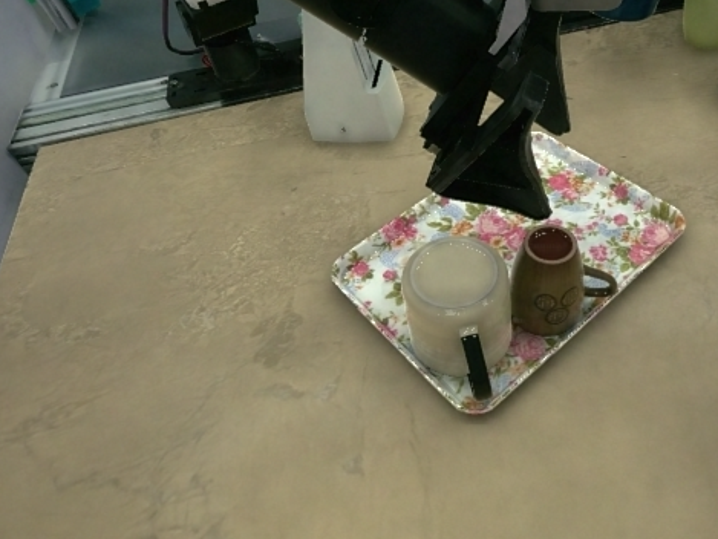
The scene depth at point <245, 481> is 45.4 cm.
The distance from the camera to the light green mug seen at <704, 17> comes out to 63.6 cm.
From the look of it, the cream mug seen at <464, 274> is 41.9 cm from the camera.
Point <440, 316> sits 40.3 cm from the camera.
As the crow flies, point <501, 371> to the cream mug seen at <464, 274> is 9.7 cm.
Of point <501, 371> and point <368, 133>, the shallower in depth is point <501, 371>.
